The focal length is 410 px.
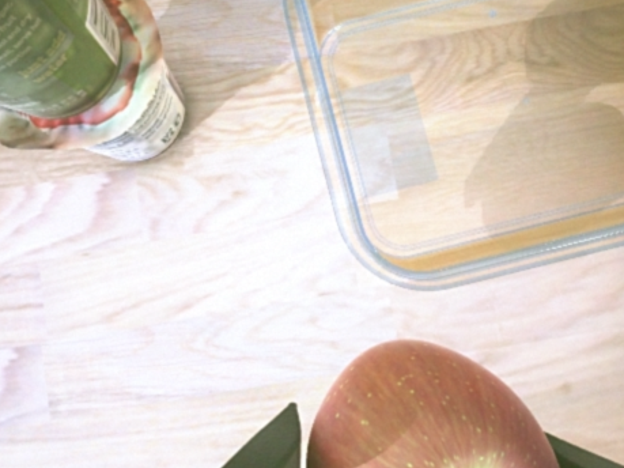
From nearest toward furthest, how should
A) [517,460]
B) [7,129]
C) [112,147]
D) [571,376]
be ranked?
[517,460] < [7,129] < [112,147] < [571,376]

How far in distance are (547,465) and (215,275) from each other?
0.203 m

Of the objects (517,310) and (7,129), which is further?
(517,310)

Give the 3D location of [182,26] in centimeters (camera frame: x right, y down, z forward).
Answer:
(-8.6, -13.8, 27.4)

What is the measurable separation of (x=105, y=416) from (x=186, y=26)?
25.7 centimetres

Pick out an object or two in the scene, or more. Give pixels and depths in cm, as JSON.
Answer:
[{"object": "yogurt cup", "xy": [146, 98], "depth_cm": 19.7}]

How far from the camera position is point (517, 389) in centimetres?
25.5

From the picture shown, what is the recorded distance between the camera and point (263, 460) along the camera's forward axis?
10.1 centimetres

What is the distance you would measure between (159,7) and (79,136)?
0.429ft

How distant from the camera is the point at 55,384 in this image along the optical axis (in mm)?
259

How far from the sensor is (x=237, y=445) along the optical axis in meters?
0.255

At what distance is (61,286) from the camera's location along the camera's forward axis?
10.36 inches

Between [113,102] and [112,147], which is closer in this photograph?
[113,102]

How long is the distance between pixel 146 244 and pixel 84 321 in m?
0.062

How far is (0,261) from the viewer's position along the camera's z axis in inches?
10.42

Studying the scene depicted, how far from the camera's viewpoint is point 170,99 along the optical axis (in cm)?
23.4

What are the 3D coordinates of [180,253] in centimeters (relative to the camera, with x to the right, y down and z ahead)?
(-8.5, 1.3, 26.4)

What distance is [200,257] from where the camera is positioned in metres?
0.263
